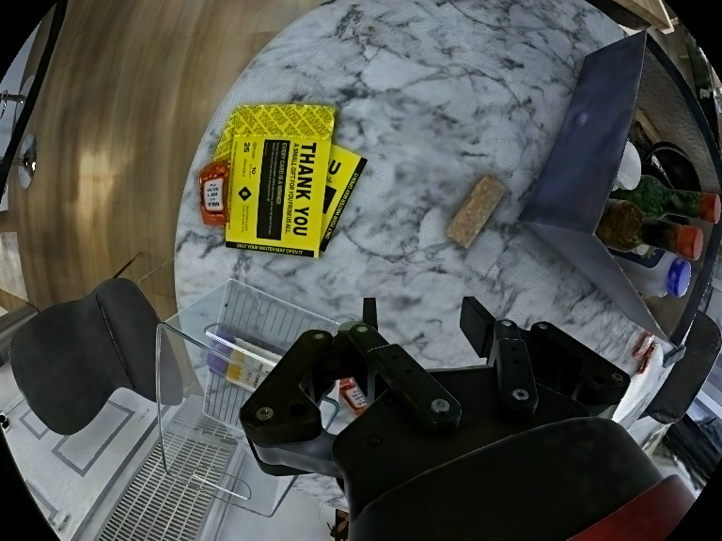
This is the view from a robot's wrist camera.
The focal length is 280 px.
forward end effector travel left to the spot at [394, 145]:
12 cm
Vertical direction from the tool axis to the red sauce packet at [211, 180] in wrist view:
up
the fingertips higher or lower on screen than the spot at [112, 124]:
lower
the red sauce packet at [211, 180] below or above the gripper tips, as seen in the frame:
above
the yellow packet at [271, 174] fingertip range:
19 cm
